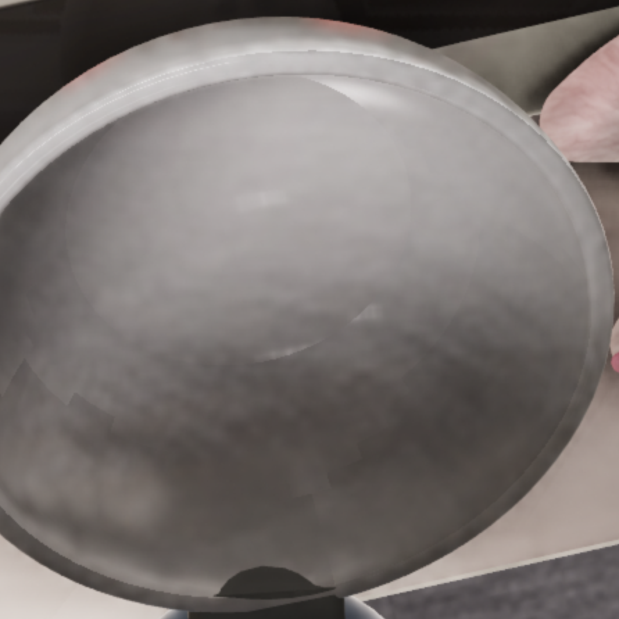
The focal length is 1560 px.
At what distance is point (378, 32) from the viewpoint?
73mm

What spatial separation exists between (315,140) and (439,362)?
0.015 m

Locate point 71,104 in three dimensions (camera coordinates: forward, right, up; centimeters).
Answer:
(7.0, -1.1, 0.9)

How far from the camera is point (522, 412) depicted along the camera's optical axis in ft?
0.289

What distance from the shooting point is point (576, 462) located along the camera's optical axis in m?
0.145

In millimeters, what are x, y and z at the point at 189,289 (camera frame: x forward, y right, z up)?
(94, -7, 1)

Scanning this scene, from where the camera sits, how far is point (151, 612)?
0.146 m

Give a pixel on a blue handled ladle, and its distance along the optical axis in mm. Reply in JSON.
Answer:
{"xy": [317, 256], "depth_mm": 94}

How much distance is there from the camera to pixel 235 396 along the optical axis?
0.313 feet

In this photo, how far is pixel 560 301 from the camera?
85mm

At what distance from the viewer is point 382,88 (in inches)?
3.31

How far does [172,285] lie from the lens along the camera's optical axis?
9.3 cm
